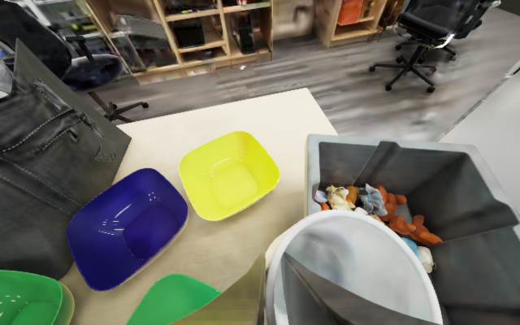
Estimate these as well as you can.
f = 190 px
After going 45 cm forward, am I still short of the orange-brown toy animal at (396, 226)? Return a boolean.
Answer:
False
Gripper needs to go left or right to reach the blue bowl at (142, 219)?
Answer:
Left.
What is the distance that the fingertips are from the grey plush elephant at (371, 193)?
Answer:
Around 33.9 cm.
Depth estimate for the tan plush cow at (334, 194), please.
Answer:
Around 36.4 cm.
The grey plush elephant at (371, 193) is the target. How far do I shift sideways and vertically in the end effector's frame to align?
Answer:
Right: 21.5 cm and down: 12.4 cm.
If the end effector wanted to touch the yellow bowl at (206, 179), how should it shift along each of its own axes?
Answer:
Left: 14.5 cm, down: 16.0 cm and forward: 33.8 cm.
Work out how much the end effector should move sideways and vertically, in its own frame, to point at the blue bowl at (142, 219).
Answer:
Left: 28.3 cm and down: 22.0 cm.
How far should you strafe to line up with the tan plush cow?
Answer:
Right: 13.9 cm.
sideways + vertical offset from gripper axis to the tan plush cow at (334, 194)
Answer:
Right: 13.9 cm and down: 12.3 cm.
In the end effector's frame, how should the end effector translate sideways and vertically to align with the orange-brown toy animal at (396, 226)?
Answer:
Right: 25.3 cm and down: 17.0 cm.
